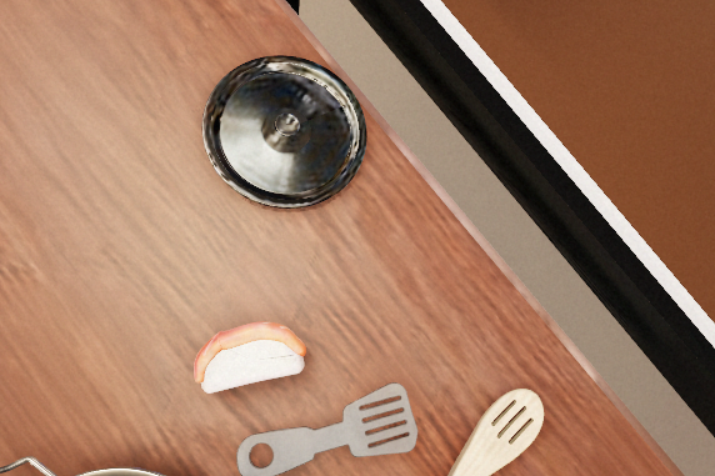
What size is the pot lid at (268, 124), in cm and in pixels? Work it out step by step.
Actual size ≈ 9.8 cm
Endpoints: (210, 95), (358, 169)
Size in the image = √((358 - 210)² + (169 - 95)²) = 165 px
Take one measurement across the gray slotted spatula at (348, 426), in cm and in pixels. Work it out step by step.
Actual size ≈ 9.7 cm
Endpoints: (237, 449), (412, 414)
Size in the image = √((412 - 237)² + (449 - 414)²) = 178 px
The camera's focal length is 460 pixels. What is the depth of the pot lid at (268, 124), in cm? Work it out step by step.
Distance = focal length × actual size / size in the image = 460 × 9.8 / 165 = 27.3 cm
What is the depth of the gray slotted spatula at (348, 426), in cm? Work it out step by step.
Distance = focal length × actual size / size in the image = 460 × 9.7 / 178 = 25.1 cm
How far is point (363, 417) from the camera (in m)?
0.26
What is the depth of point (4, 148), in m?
0.25
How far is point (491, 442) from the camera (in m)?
0.27
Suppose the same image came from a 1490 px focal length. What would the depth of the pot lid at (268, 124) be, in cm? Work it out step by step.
Distance = focal length × actual size / size in the image = 1490 × 9.8 / 165 = 88.5 cm
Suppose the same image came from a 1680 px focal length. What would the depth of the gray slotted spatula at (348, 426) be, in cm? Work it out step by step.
Distance = focal length × actual size / size in the image = 1680 × 9.7 / 178 = 91.6 cm
